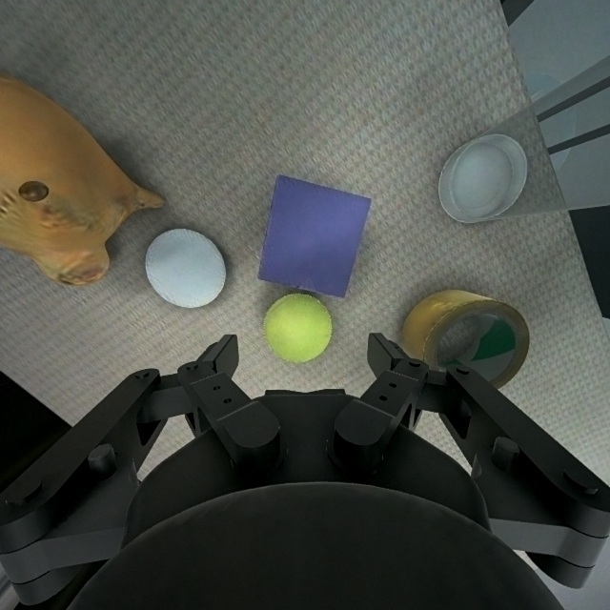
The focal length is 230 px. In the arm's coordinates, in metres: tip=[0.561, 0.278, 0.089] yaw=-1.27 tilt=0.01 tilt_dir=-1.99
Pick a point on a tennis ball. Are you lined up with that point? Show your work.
Tennis ball: pixel (296, 336)
Going straight down, the gripper lands at: (302, 324)
Gap right in the picture ≈ -0.005 m
Gap up in the picture ≈ -0.010 m
Picture right, in the arm's axes = (cos(yaw), sin(yaw)) = (cos(-1.27), sin(-1.27)) = (0.296, -0.955)
Picture up, in the arm's axes = (-sin(yaw), cos(yaw)) = (0.955, 0.296)
Move = gap right × picture right + gap up × picture up = -0.005 × (0.296, -0.955) + (-0.010) × (0.955, 0.296) = (-0.011, 0.002) m
Target = tip + move = (0.561, 0.278) + (-0.011, 0.002) = (0.550, 0.280) m
Distance to move = √((-0.011)² + 0.002²) = 0.011 m
Lined up (within 0.02 m)? 0.011 < 0.02, so yes
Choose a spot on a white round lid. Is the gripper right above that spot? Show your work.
White round lid: pixel (199, 271)
Going straight down, the gripper lands at: (302, 324)
Gap right in the picture ≈ -0.101 m
Gap up in the picture ≈ 0.040 m
Picture right, in the arm's axes = (cos(yaw), sin(yaw)) = (cos(-1.27), sin(-1.27)) = (0.296, -0.955)
Picture up, in the arm's axes = (-sin(yaw), cos(yaw)) = (0.955, 0.296)
Move = gap right × picture right + gap up × picture up = -0.101 × (0.296, -0.955) + 0.040 × (0.955, 0.296) = (0.008, 0.108) m
Target = tip + move = (0.561, 0.278) + (0.008, 0.108) = (0.569, 0.386) m
Distance to move = √(0.008² + 0.108²) = 0.108 m
Lined up (within 0.02 m)? 0.108 ≥ 0.02, so no
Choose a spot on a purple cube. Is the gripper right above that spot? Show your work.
Purple cube: pixel (299, 259)
Going straight down, the gripper lands at: (302, 324)
Gap right in the picture ≈ -0.002 m
Gap up in the picture ≈ 0.054 m
Picture right, in the arm's axes = (cos(yaw), sin(yaw)) = (cos(-1.27), sin(-1.27)) = (0.296, -0.955)
Picture up, in the arm's axes = (-sin(yaw), cos(yaw)) = (0.955, 0.296)
Move = gap right × picture right + gap up × picture up = -0.002 × (0.296, -0.955) + 0.054 × (0.955, 0.296) = (0.051, 0.018) m
Target = tip + move = (0.561, 0.278) + (0.051, 0.018) = (0.612, 0.296) m
Distance to move = √(0.051² + 0.018²) = 0.054 m
Lined up (within 0.02 m)? 0.054 ≥ 0.02, so no
